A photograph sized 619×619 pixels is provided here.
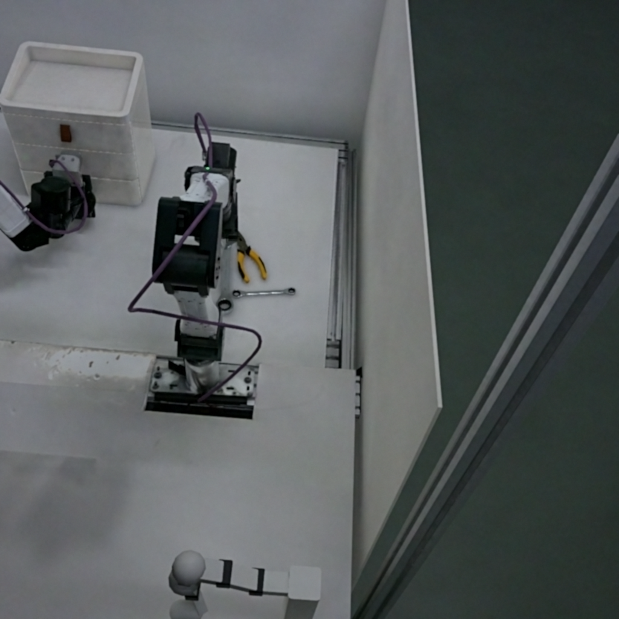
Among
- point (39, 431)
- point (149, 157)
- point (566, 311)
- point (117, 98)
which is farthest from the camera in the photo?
point (149, 157)

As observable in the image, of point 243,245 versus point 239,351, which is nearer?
point 239,351

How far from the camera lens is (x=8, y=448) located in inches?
47.70

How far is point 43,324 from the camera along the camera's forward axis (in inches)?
54.56

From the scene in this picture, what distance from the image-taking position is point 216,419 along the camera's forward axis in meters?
1.283

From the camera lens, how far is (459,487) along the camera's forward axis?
32.28 inches

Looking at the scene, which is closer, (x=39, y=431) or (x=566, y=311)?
(x=566, y=311)

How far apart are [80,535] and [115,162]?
80.4 cm

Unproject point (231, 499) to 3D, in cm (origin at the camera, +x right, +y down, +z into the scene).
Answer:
(-13.7, 33.5, 119.0)

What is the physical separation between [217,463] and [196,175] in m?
0.516

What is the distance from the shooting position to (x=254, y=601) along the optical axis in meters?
1.090

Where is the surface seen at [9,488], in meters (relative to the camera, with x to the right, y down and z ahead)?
(-0.520, 0.309, 1.168)

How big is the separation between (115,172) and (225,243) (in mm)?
352

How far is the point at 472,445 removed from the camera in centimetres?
71.0

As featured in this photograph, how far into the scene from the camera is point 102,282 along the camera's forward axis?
4.806 ft

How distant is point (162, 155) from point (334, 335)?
0.684 metres

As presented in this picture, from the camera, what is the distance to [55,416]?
4.129ft
